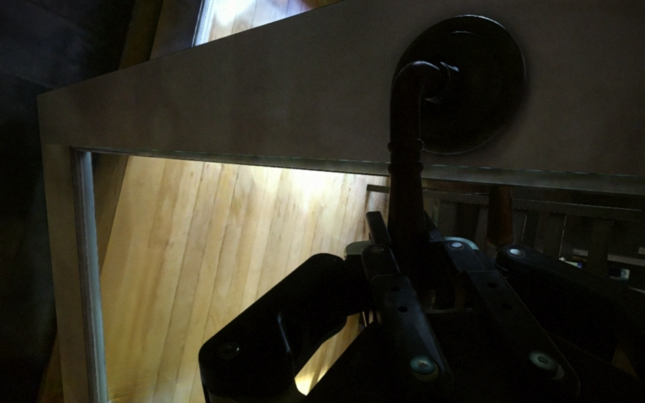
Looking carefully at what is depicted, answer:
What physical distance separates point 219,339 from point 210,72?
0.293m

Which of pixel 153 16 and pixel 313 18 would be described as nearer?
pixel 313 18

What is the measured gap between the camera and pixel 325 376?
0.083 metres

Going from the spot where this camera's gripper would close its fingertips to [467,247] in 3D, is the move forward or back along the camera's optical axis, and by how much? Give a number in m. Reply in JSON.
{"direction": "back", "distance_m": 0.043}

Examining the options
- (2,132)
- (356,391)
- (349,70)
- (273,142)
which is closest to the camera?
(356,391)

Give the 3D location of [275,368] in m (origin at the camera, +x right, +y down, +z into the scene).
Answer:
(-0.011, 0.038, 0.081)

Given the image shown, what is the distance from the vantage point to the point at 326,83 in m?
0.240

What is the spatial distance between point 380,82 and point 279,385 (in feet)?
0.590

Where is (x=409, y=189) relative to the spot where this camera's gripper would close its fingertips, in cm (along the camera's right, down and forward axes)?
(0.0, -1.7, -3.3)

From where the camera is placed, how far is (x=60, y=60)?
812 millimetres

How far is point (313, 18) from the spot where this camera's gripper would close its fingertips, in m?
0.159

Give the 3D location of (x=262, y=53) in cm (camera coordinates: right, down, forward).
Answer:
(-4.7, -11.7, 27.8)

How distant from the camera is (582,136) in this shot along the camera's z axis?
0.500ft

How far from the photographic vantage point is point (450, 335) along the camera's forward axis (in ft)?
0.299

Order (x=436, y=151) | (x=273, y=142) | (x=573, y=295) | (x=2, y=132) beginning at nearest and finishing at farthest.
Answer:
(x=573, y=295), (x=436, y=151), (x=273, y=142), (x=2, y=132)

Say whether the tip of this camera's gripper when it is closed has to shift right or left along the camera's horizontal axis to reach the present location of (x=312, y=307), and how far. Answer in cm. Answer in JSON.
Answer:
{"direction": "left", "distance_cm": 3.9}

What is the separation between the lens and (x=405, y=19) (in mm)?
199

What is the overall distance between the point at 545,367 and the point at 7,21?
1.050 metres

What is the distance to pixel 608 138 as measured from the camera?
0.482 ft

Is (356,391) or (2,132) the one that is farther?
(2,132)

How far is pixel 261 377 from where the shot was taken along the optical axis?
81 millimetres

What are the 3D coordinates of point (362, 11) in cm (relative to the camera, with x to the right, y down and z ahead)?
(2.4, -11.6, 21.7)

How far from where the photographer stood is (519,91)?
16.1 centimetres

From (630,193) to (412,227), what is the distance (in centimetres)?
9.6

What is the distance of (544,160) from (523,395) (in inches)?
4.82

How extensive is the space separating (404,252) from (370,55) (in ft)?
0.434

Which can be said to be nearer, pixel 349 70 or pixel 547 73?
pixel 547 73
